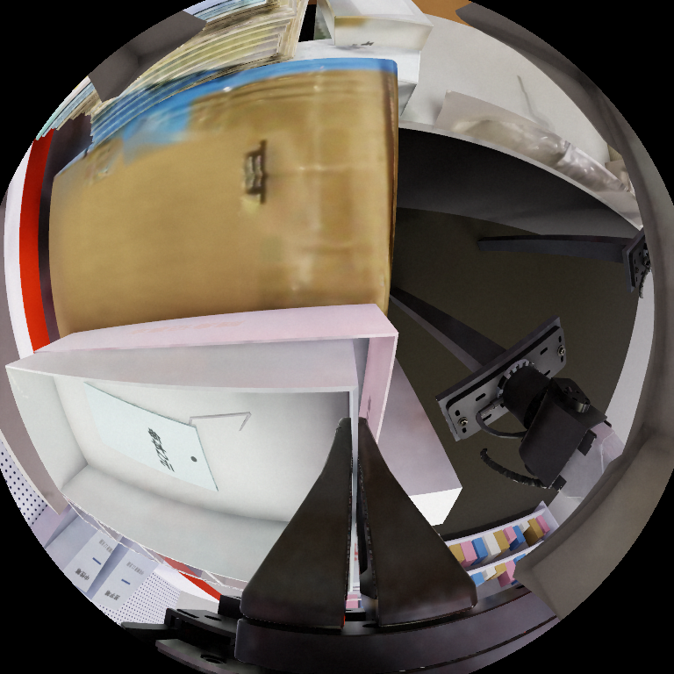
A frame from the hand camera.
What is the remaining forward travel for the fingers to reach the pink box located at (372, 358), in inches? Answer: 2.7 in
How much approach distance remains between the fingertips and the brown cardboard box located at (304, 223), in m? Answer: 0.113 m
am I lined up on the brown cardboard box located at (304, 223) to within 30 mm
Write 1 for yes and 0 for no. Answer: 0
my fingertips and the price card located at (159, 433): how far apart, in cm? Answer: 14.7 cm
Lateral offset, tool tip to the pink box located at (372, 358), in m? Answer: right by 0.016 m
